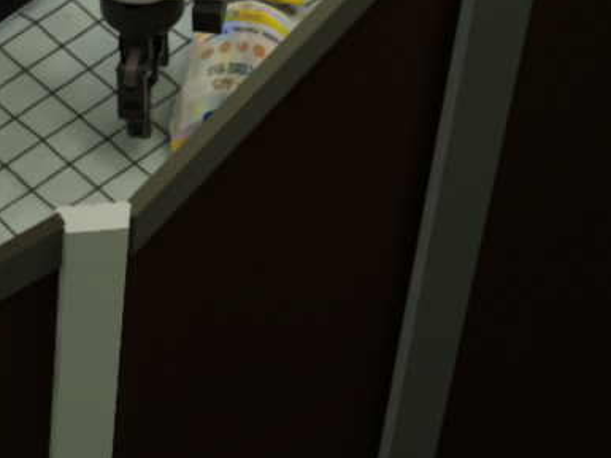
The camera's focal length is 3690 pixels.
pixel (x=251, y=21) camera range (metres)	3.36
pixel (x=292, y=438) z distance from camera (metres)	2.36
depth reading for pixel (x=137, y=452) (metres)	2.10
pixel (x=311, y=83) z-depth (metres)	2.07
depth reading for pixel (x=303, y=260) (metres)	2.21
